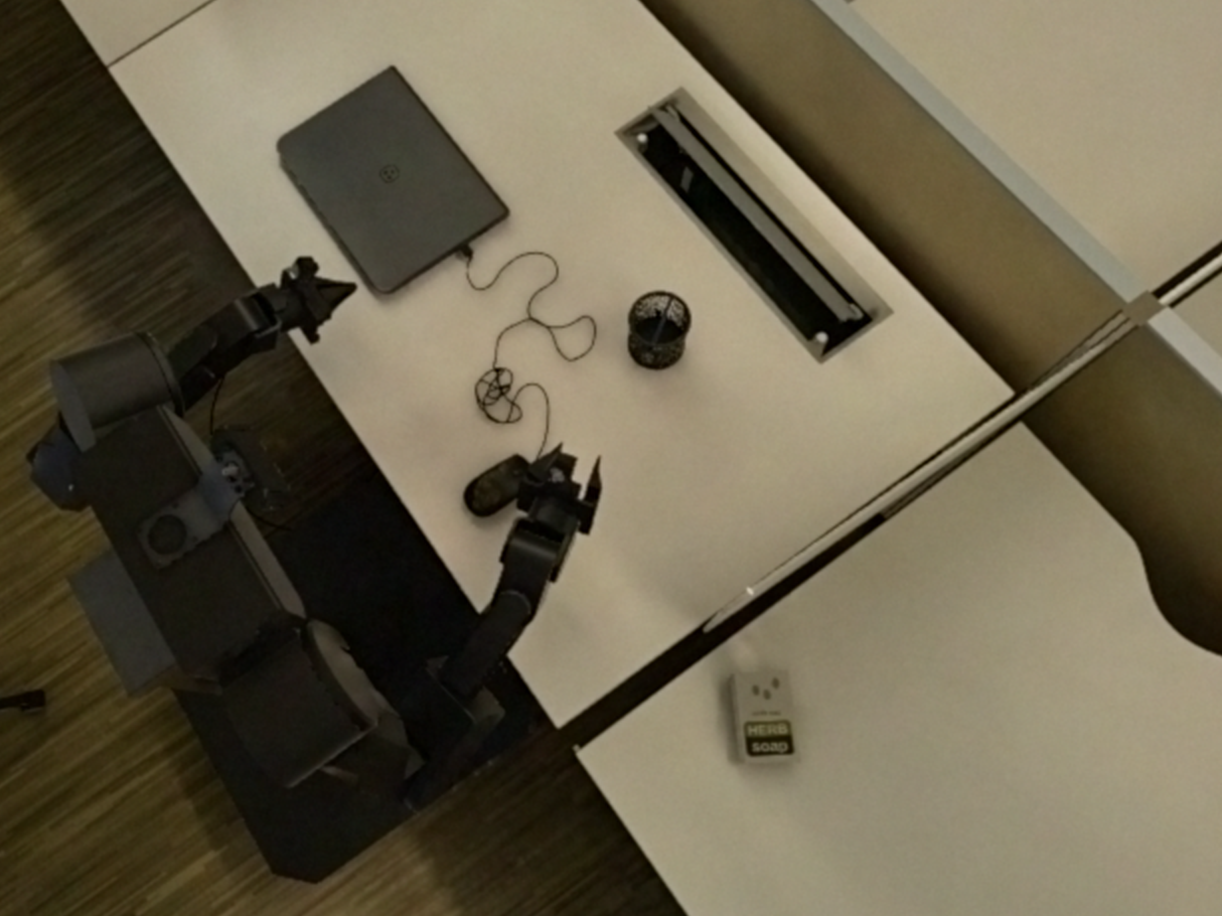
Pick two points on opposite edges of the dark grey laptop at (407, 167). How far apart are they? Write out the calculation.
Real size: about 24.5 cm
Edges: (328, 224), (451, 136)
Size in the image = sqrt((451 - 328)^2 + (224 - 136)^2) = 151 px
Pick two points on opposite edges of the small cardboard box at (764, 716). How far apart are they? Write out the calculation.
Real size: about 11.5 cm
Edges: (759, 671), (770, 762)
Size in the image = sqrt((770 - 759)^2 + (762 - 671)^2) = 92 px
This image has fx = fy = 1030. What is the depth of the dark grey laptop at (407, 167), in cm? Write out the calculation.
Distance from the camera = focal length * real size / size in the image = 1030 * 24.5 / 151 = 167.1 cm
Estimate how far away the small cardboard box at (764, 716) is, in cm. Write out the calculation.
Distance from the camera = focal length * real size / size in the image = 1030 * 11.5 / 92 = 128.8 cm
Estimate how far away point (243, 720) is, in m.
0.953
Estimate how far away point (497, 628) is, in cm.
123.8
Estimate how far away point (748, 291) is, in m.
1.543
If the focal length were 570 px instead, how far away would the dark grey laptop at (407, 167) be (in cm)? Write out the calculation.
Distance from the camera = focal length * real size / size in the image = 570 * 24.5 / 151 = 92.5 cm
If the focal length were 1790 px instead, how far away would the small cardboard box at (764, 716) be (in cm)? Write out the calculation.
Distance from the camera = focal length * real size / size in the image = 1790 * 11.5 / 92 = 223.8 cm
